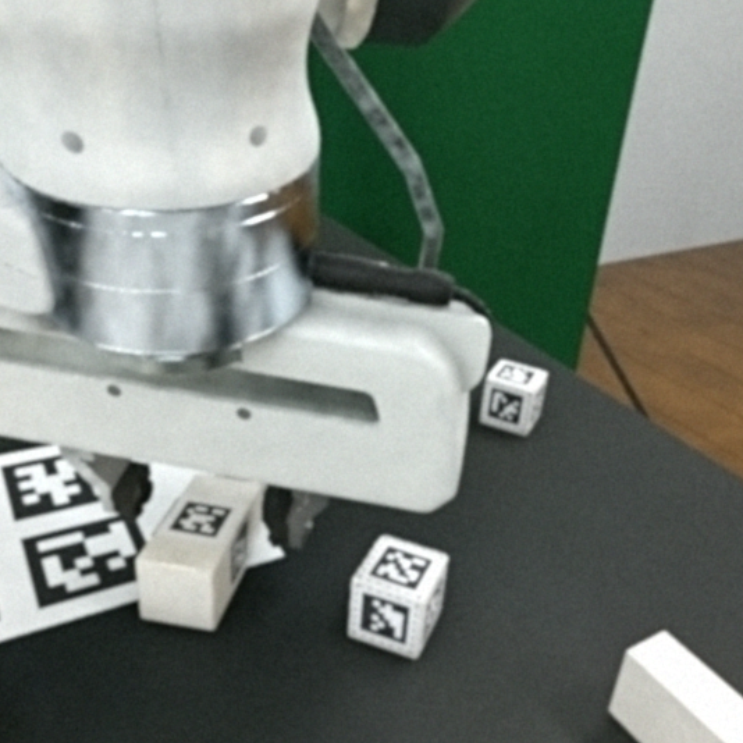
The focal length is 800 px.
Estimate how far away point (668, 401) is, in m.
2.142
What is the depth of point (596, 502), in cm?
41.7
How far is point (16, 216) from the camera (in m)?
0.208
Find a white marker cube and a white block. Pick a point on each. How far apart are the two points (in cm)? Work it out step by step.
White marker cube: pixel (383, 619), depth ≈ 30.6 cm
White block: pixel (177, 583), depth ≈ 30.2 cm
Offset across the image ≈ 7.9 cm
Depth offset = 30.6 − 30.2 = 0.4 cm
Straight-line distance = √(offset across the image² + depth offset²) = √(7.9² + 0.4²) = 7.9 cm
